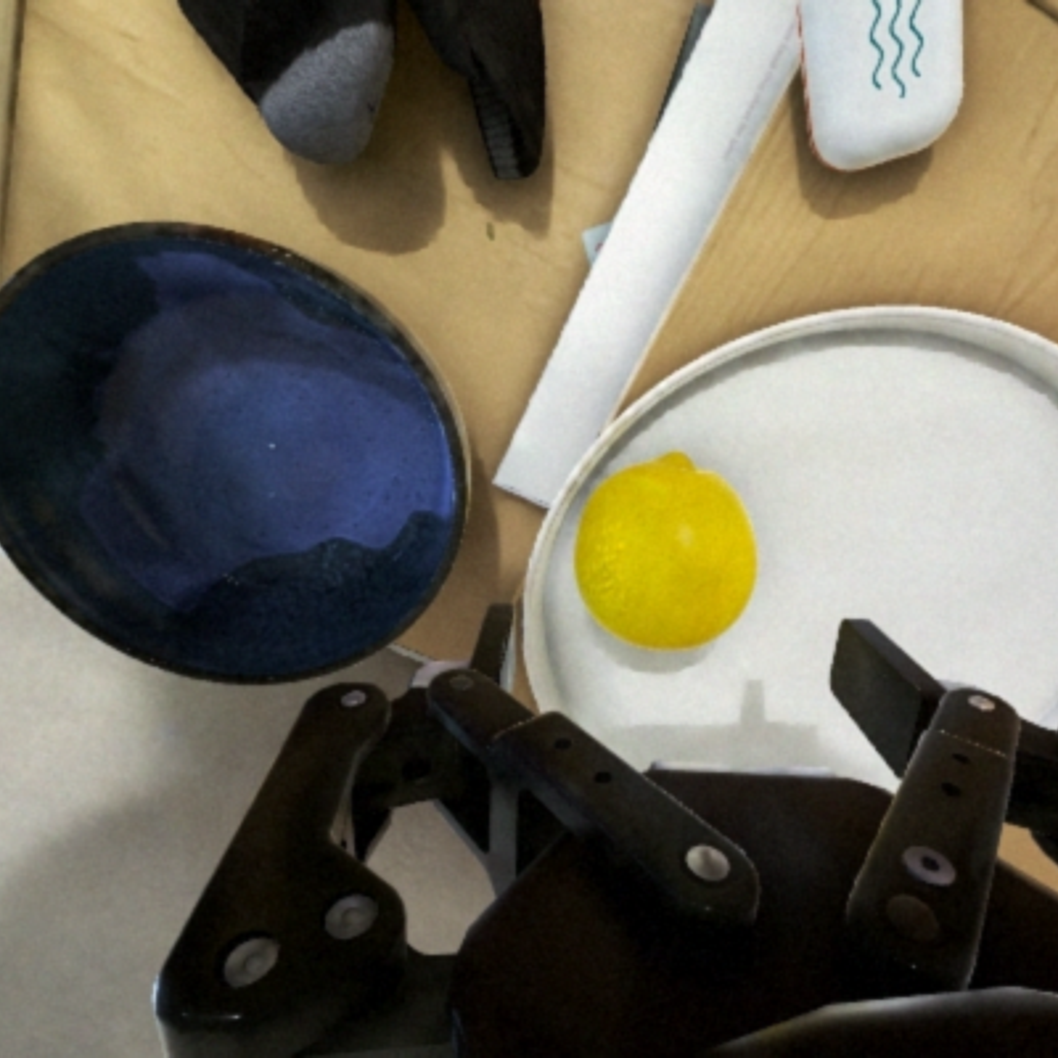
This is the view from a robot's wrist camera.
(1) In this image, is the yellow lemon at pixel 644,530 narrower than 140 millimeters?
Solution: Yes.
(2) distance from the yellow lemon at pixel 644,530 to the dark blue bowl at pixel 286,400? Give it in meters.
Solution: 0.179 meters.
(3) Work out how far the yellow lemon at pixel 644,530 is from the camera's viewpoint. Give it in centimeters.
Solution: 19.3 centimeters.
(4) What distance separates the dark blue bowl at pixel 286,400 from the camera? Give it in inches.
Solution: 10.6 inches.
